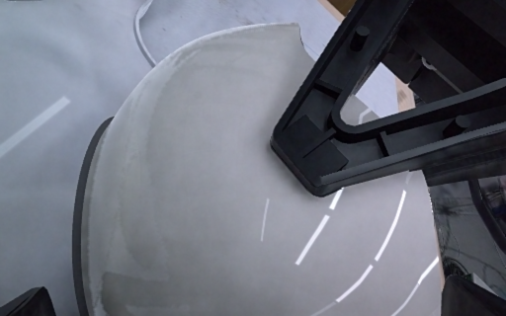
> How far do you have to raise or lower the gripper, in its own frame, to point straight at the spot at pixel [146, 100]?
0.046 meters up.
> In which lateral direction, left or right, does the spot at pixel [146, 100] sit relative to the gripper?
Left.
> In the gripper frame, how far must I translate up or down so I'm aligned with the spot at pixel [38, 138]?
0.005 meters up.
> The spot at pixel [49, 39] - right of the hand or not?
No.
